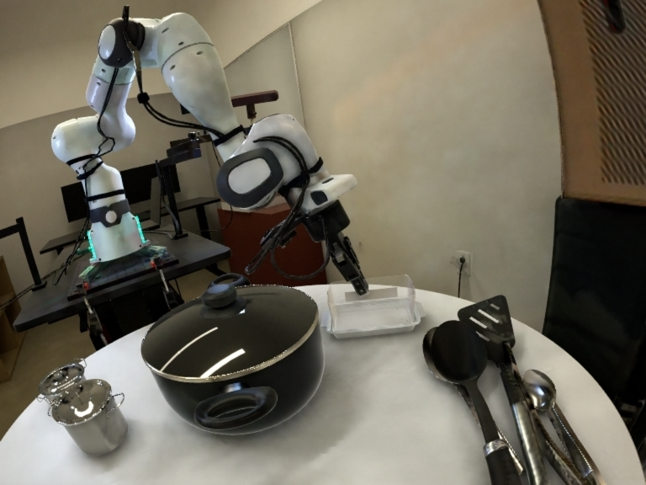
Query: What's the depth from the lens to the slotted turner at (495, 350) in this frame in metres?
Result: 0.406 m.
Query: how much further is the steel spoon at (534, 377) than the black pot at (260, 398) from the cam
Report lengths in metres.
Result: 0.050 m.
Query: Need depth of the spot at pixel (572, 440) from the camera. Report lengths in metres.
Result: 0.218 m.
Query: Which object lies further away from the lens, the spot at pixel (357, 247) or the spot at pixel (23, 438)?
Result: The spot at pixel (357, 247).
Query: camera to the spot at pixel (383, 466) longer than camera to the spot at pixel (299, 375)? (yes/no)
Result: No.
